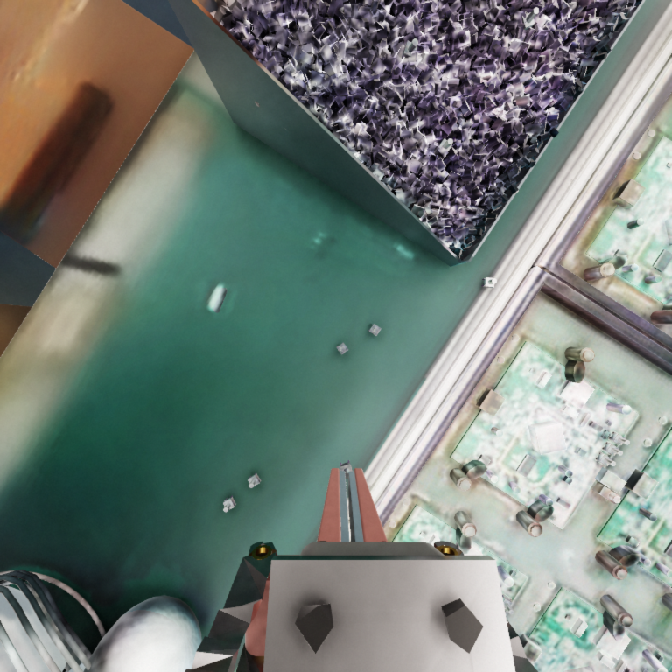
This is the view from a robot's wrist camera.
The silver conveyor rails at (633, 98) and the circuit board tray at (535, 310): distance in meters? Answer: around 0.156 m
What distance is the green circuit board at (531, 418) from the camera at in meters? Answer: around 0.214 m
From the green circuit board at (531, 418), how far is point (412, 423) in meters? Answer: around 0.086 m
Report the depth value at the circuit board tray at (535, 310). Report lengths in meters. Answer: around 0.214 m
